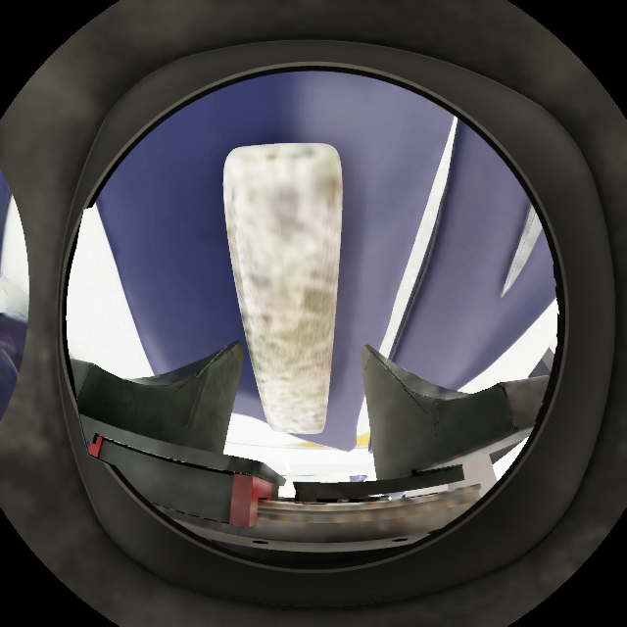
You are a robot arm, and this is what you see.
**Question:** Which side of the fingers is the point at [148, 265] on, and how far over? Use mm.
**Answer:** From here, 109mm left.

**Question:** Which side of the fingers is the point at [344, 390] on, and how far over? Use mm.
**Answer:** From here, 36mm right.

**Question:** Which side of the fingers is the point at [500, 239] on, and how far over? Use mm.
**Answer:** From here, 134mm right.

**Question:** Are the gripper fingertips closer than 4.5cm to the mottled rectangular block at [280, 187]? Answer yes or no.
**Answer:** no

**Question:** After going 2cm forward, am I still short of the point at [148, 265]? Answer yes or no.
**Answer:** yes

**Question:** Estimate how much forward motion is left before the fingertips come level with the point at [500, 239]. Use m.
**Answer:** 0.046m ahead.

